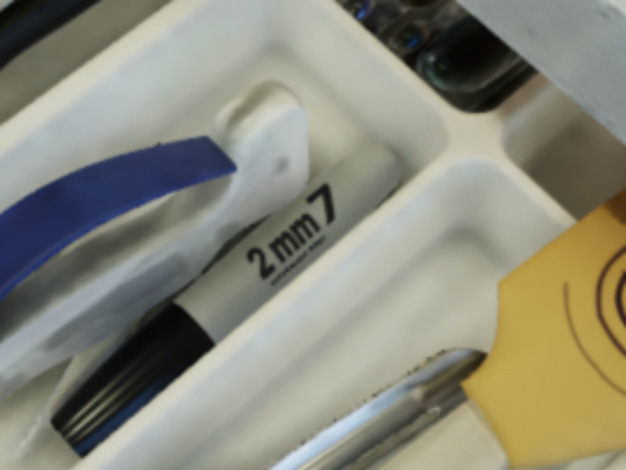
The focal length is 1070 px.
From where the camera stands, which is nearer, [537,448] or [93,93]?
[537,448]

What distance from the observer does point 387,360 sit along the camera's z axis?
1.117ft

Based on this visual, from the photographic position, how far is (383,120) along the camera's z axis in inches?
13.96

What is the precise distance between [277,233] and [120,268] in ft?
0.17

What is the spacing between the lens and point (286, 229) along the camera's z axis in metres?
0.34

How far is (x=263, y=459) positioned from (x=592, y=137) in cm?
15.4

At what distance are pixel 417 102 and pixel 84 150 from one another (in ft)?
0.36

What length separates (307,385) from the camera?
13.28 inches

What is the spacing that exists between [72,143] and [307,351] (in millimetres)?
99

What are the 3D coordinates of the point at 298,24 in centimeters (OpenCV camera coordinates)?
(-0.5, -7.1, 35.7)

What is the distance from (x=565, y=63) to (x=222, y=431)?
6.23 inches

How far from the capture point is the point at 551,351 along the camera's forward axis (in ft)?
0.94

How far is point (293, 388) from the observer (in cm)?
33.7

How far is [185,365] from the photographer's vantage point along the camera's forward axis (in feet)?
1.06

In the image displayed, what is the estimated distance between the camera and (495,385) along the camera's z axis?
0.29m

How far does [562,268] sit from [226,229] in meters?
0.10

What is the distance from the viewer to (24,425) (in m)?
0.33

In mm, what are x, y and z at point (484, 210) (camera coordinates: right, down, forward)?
(54, -8, 340)

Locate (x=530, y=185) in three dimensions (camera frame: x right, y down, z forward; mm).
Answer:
(63, -15, 314)
